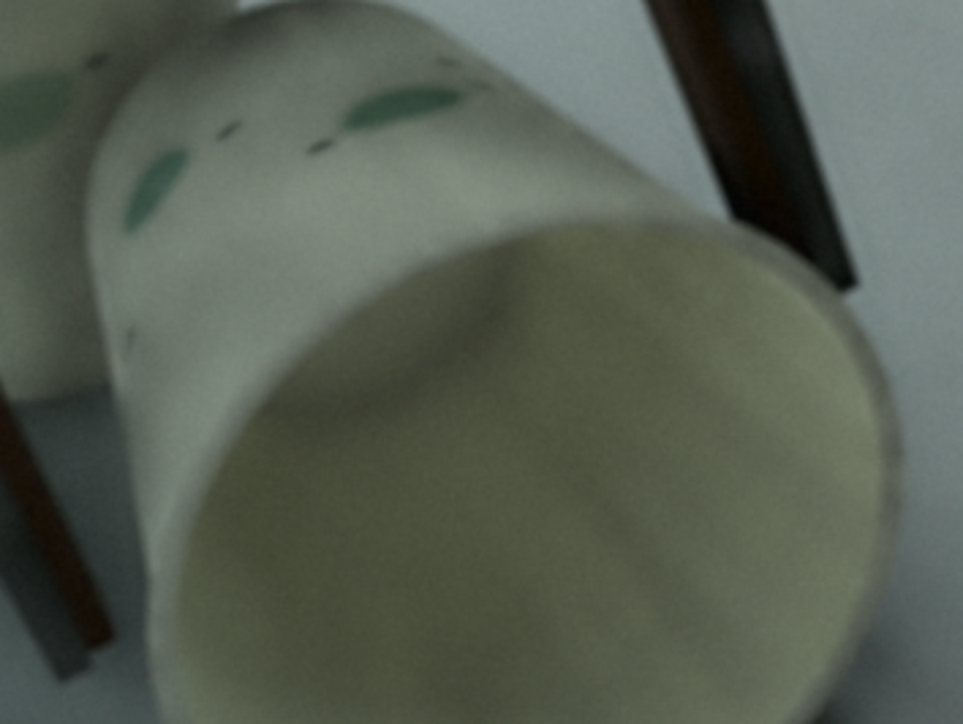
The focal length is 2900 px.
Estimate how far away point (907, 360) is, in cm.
35.3
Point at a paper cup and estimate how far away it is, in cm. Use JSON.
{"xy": [368, 523], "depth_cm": 32.7}
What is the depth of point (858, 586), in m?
0.287
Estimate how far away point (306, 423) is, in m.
0.342
